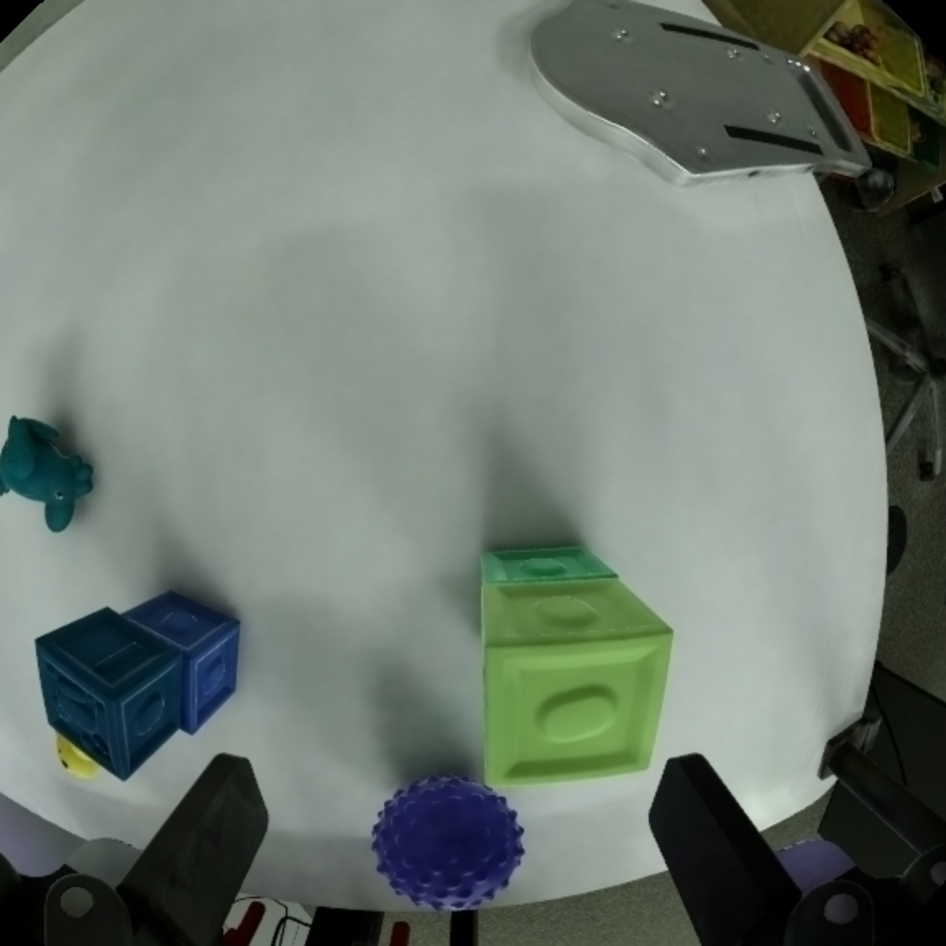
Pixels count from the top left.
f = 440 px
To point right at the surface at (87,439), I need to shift 0.251 m left and 0.071 m up.
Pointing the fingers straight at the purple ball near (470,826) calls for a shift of 0.004 m right and 0.119 m down.
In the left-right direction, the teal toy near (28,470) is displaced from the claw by 0.265 m left.
